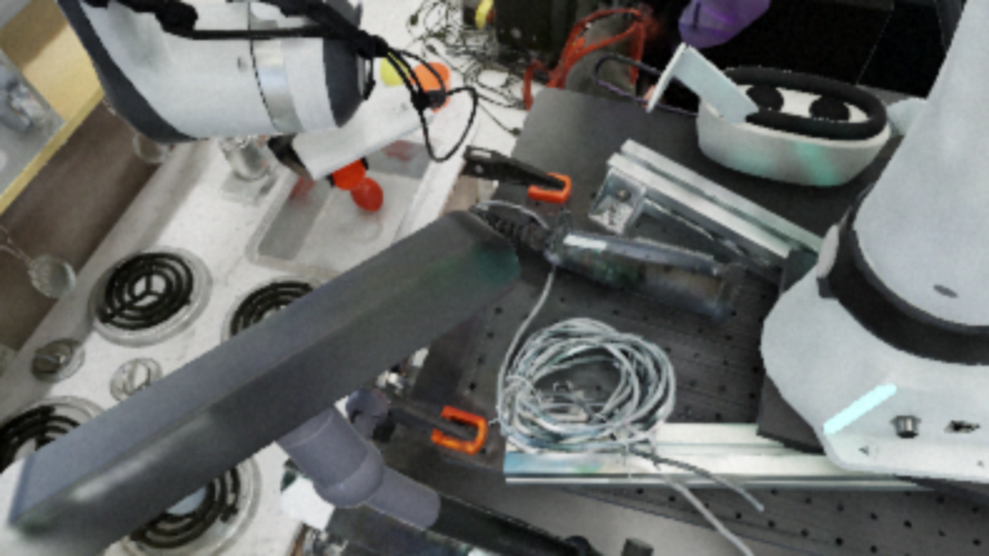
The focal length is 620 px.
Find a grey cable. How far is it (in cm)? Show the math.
Position in the image: (577, 341)
Opposite edges: (511, 368), (665, 422)
Size in pixels = √((665 − 511)² + (422 − 368)²) = 163 px
True size ≈ 12.4 cm
Distance from the camera = focal length × true size ÷ size in pixels = 620 × 12.4 ÷ 163 = 47.2 cm
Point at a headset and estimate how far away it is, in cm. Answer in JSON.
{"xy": [807, 121], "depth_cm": 57.9}
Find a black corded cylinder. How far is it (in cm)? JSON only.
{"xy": [667, 276], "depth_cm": 51.3}
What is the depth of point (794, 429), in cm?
45.0
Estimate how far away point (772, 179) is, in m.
0.640
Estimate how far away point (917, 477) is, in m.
0.438
